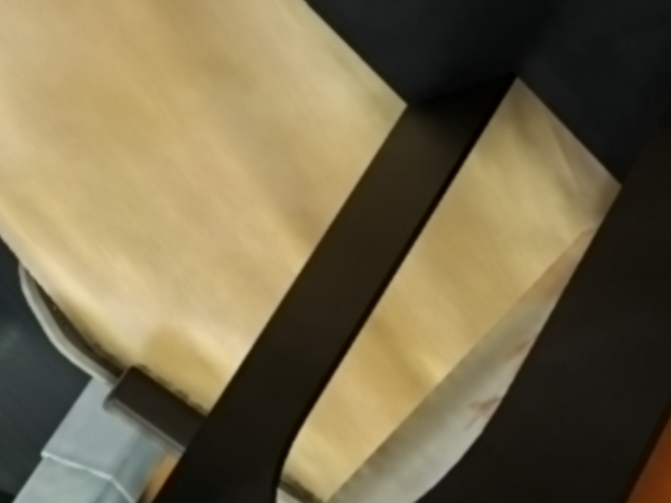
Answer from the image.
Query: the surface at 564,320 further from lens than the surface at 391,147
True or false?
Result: False.
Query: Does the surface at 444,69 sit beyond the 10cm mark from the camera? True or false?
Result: True.
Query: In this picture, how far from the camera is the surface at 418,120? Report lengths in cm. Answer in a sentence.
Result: It's 33.2cm away.
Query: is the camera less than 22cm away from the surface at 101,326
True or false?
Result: False.
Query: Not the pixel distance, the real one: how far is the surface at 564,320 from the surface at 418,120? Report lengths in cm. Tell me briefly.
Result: Roughly 10.0cm in a straight line.
